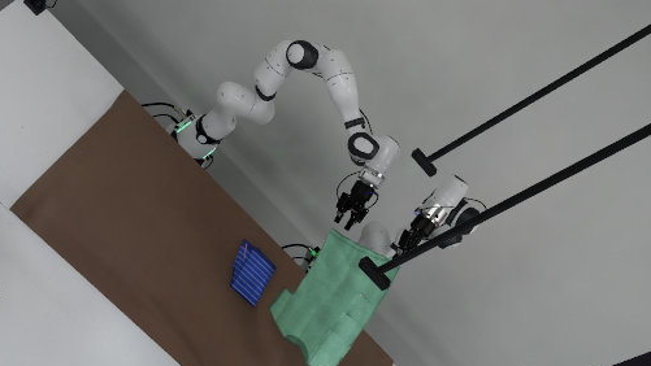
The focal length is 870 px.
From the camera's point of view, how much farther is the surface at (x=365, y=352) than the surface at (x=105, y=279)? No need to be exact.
80 cm

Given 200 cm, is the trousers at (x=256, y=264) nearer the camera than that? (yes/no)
No

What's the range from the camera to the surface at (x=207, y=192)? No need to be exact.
330 cm

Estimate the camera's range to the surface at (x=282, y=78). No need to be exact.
325 cm

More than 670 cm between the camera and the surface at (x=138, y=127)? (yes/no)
No

